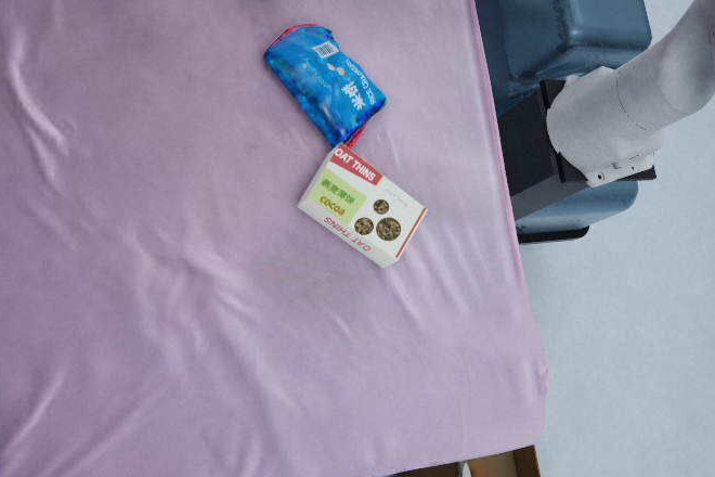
* **the blue snack bag overall length:** 16.5 centimetres
